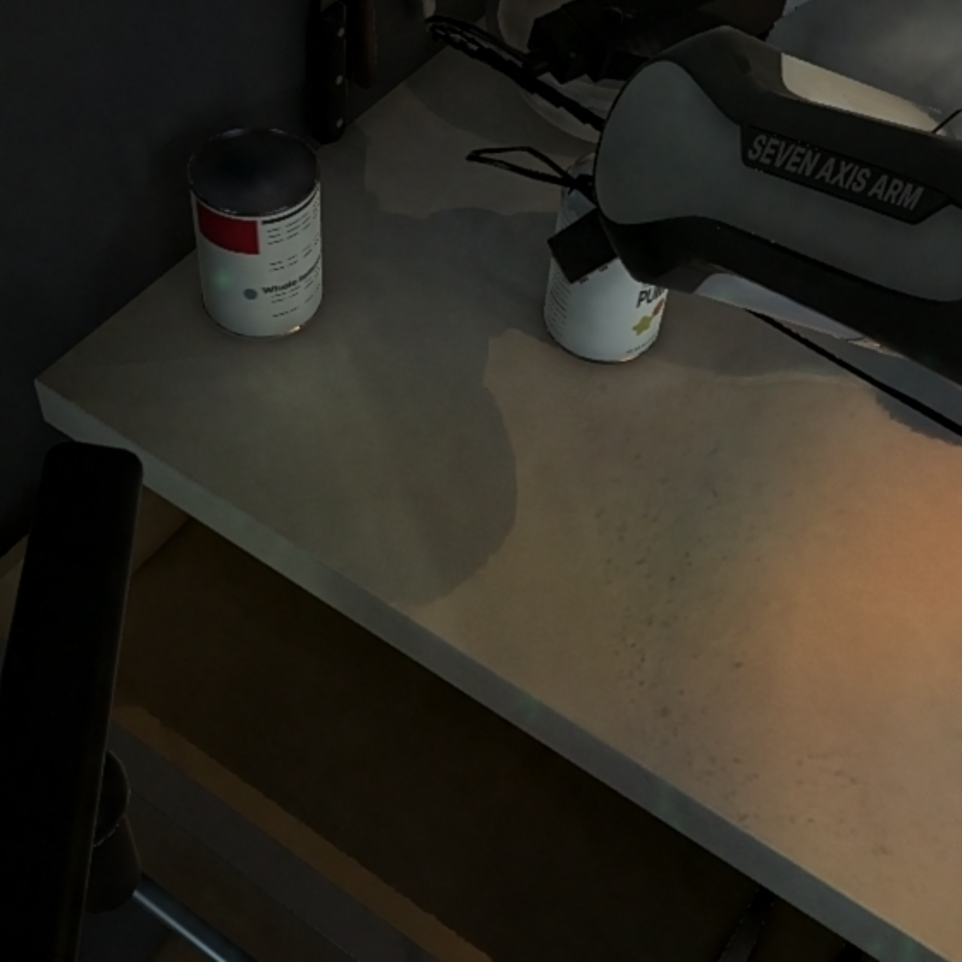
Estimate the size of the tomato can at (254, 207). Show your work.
Real size: about 13.0 cm
Edge pixels: (252, 127), (258, 340)
Size in the image = sqrt((258 - 252)^2 + (340 - 127)^2) = 213 px
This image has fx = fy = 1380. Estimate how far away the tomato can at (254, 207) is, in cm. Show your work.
Depth = focal length * real size / size in the image = 1380 * 13.0 / 213 = 84.2 cm
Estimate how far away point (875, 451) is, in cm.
83.2
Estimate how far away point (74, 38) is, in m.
0.714
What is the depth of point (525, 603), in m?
0.742
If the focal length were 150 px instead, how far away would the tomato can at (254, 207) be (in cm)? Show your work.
Depth = focal length * real size / size in the image = 150 * 13.0 / 213 = 9.2 cm
